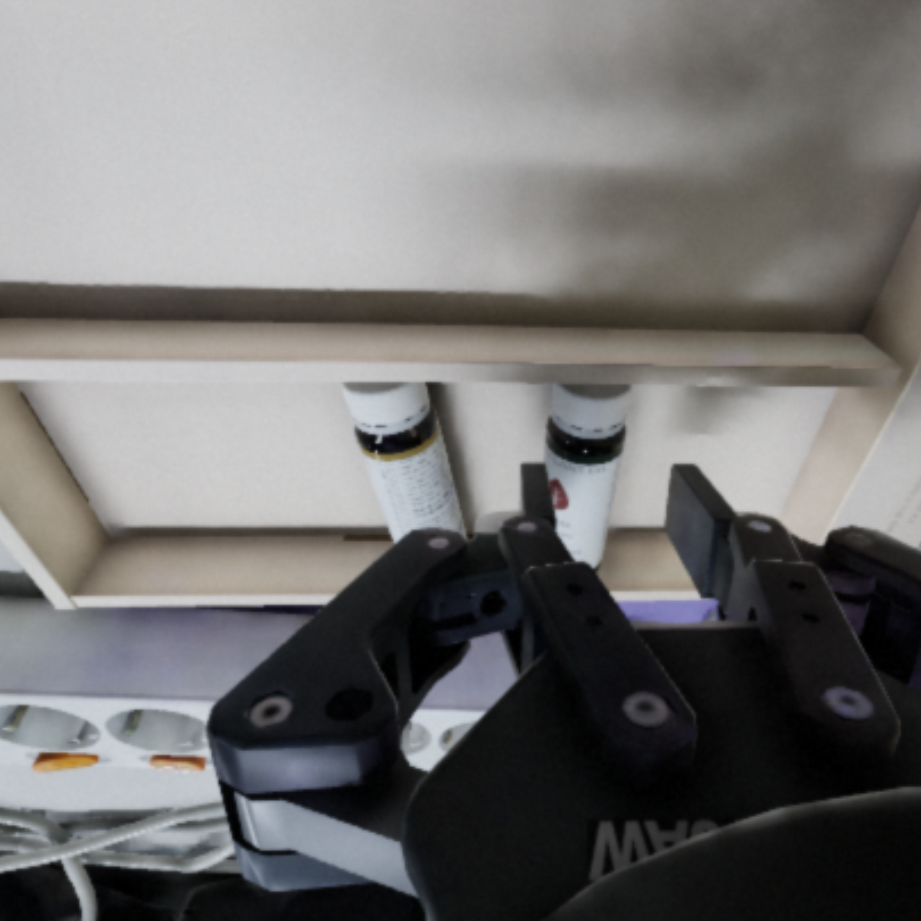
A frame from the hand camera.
Q: Vertical offset of the spot at (794, 428) w.r.t. gripper axis, end-effector frame.
A: 11 millimetres up.
Q: Left/right offset of the spot at (785, 392) with respect to the end effector?
A: 59 millimetres to the right.
Q: Need to know: does aligning with the spot at (794, 428) require a leftward move of the jaws?
A: No.
Q: Along the gripper's forward direction, how far do the fingertips have left to the spot at (794, 428)?
A: ~26 millimetres.
Q: In gripper-forward terms, how far away is the spot at (785, 392) from the tips?
A: ~21 millimetres.
